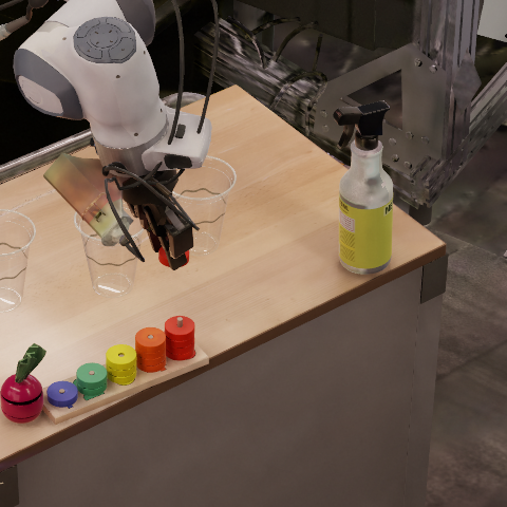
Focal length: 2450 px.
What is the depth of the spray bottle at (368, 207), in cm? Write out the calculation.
Physical size ~ 6.7 cm
Opposite edges: (339, 207), (392, 207)
Size in the image = 392 - 339 = 53 px
Distance = focal length * physical size / size in the image = 2450 * 6.7 / 53 = 309.7 cm
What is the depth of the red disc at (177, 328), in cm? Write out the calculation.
Physical size ~ 3.7 cm
Opposite edges: (164, 328), (195, 328)
Size in the image = 195 - 164 = 31 px
Distance = focal length * physical size / size in the image = 2450 * 3.7 / 31 = 292.4 cm
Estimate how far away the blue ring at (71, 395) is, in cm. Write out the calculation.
Physical size ~ 3.7 cm
Opposite edges: (46, 394), (77, 394)
Size in the image = 77 - 46 = 31 px
Distance = focal length * physical size / size in the image = 2450 * 3.7 / 31 = 292.4 cm
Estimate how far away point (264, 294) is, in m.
3.095
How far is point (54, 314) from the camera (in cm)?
306.5
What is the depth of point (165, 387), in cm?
297.2
